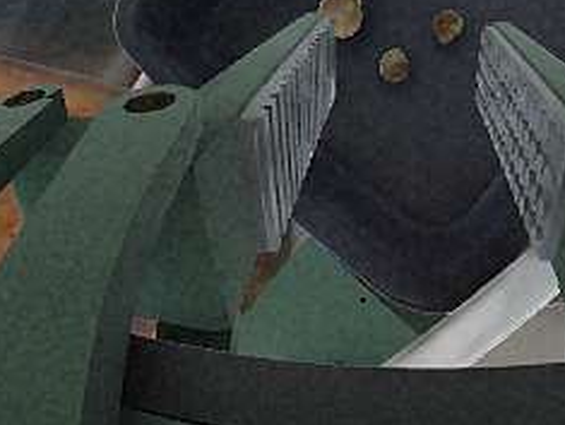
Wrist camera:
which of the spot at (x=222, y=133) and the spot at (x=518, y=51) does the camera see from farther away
The spot at (x=518, y=51).
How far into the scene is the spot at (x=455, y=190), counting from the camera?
213 millimeters.
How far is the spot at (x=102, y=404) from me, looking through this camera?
20 millimeters.
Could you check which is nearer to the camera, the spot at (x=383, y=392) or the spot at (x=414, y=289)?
The spot at (x=383, y=392).
